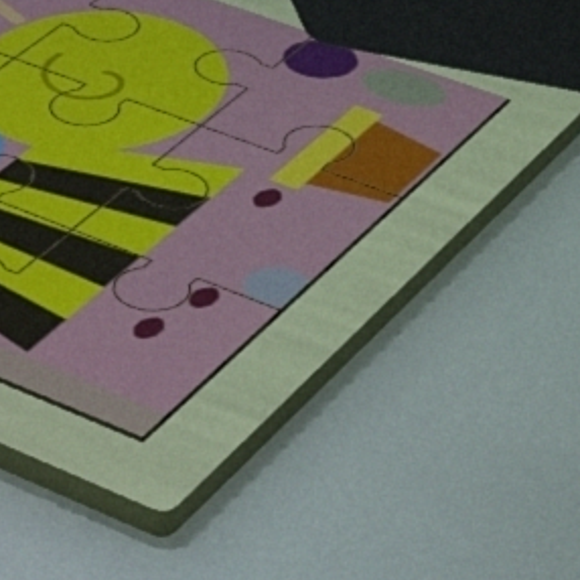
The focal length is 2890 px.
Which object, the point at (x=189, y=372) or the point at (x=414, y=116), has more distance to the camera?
point at (x=414, y=116)
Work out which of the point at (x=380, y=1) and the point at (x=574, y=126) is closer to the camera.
point at (x=380, y=1)
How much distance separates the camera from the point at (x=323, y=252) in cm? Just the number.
34.9
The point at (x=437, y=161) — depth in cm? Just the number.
36.8
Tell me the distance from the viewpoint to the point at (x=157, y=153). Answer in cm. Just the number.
36.6
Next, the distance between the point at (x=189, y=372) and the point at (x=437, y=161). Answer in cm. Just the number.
5.7
